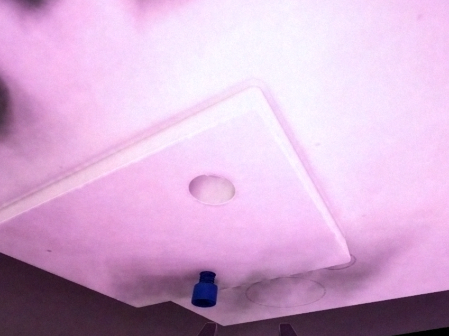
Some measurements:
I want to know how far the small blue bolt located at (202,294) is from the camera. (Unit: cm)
Approx. 12.4 centimetres.

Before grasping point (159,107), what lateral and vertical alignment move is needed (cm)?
3.0 centimetres left; 8.0 centimetres up.

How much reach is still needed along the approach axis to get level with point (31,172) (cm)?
Approx. 3.0 centimetres.

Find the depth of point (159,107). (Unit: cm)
Approx. 8.4 centimetres.

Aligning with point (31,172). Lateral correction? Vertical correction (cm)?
9.2 centimetres left; 5.0 centimetres up.

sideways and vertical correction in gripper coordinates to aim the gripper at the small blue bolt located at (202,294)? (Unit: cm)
2.4 centimetres left; 1.6 centimetres down.

